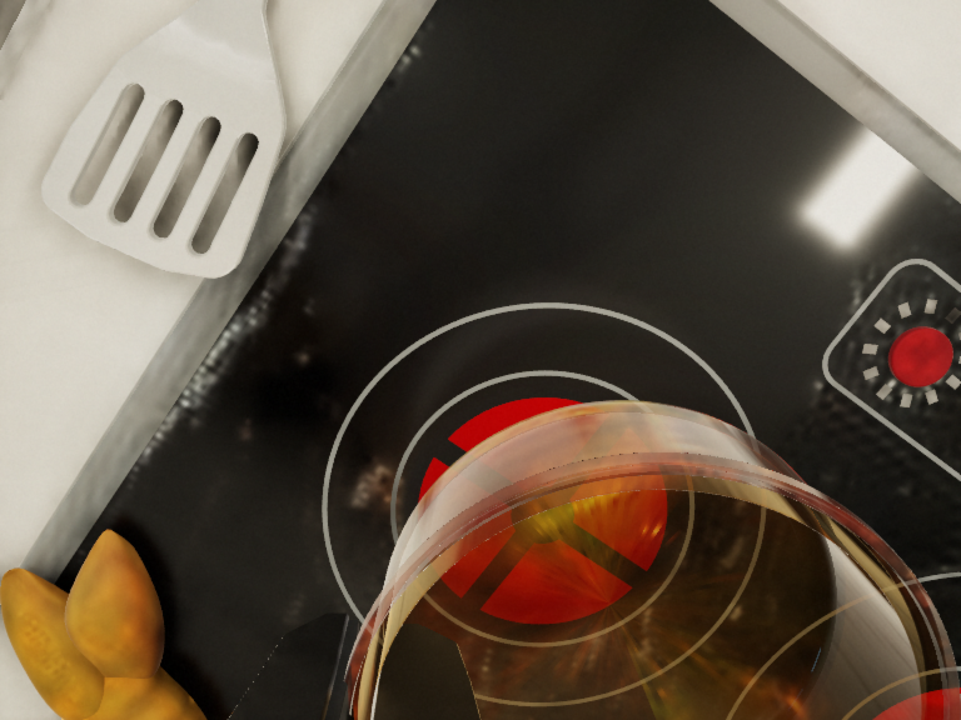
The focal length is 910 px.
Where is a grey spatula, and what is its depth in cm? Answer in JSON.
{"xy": [202, 49], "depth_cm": 16.2}
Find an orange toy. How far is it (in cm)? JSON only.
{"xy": [64, 633], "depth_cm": 18.6}
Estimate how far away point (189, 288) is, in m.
0.178
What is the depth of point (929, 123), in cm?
17.0
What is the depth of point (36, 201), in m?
0.173
